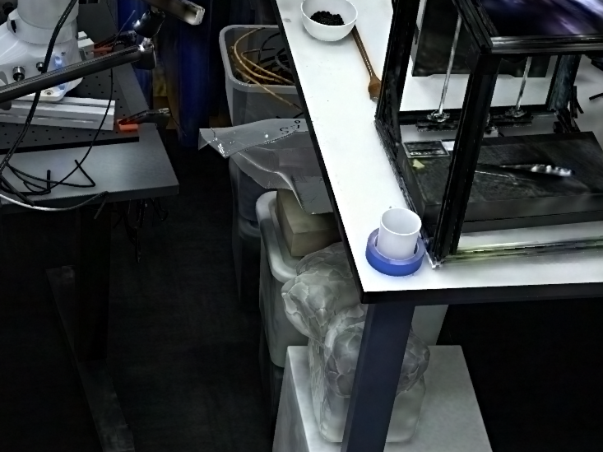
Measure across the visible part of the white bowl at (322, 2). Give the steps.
Actual size ≈ 11.5 cm
Edges: (302, 17), (356, 17)
Apparent size = 356 − 302 = 54 px
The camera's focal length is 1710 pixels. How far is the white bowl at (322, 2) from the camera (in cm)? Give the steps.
Depth = focal length × actual size ÷ apparent size = 1710 × 11.5 ÷ 54 = 364.2 cm
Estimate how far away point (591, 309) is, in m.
4.309
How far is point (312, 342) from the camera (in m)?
3.482
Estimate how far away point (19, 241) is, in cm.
415.1
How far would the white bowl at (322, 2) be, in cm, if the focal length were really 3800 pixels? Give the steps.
Depth = focal length × actual size ÷ apparent size = 3800 × 11.5 ÷ 54 = 809.3 cm
